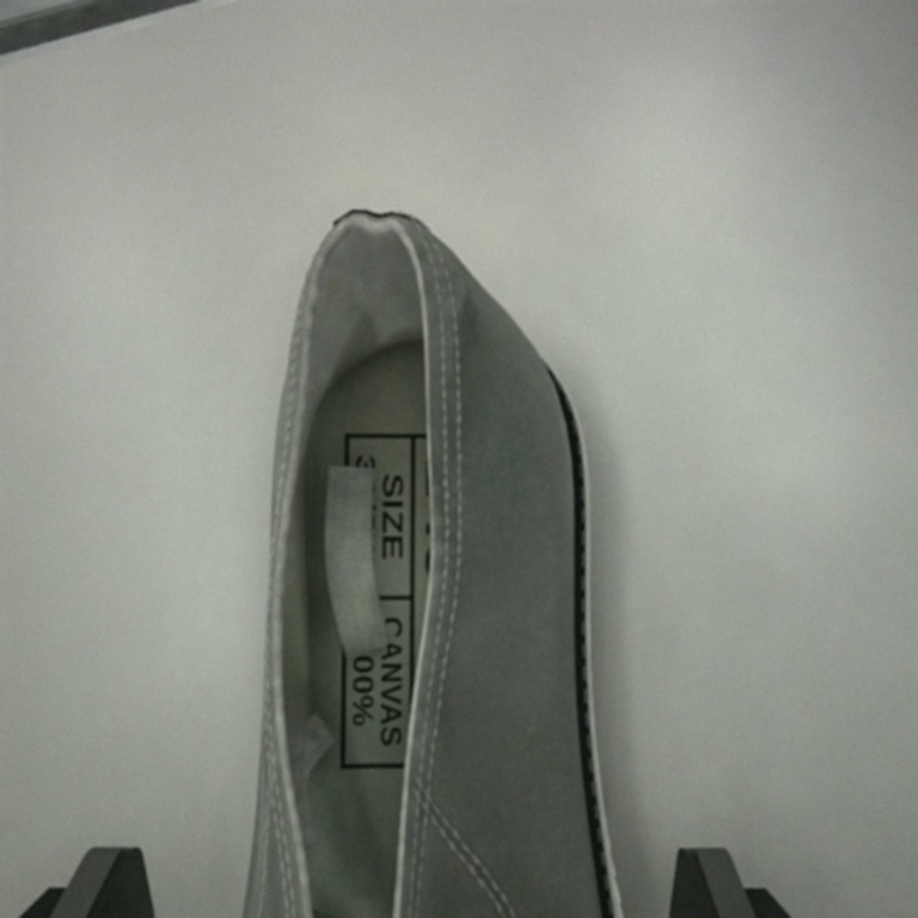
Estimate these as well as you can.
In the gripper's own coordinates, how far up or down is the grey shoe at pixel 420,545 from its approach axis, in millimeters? Up 35 millimeters
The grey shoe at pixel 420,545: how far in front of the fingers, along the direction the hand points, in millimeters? 46 millimeters
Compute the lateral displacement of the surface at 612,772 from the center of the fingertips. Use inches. Right 1.7 inches
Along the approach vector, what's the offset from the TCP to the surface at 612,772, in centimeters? 3.9 centimeters
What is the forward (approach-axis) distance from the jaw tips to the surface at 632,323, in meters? 0.088 meters
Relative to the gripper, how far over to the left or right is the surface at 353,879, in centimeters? Left 1.4 centimeters
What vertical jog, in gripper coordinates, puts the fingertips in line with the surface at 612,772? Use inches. Down 0.7 inches
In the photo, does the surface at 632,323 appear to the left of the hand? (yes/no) No
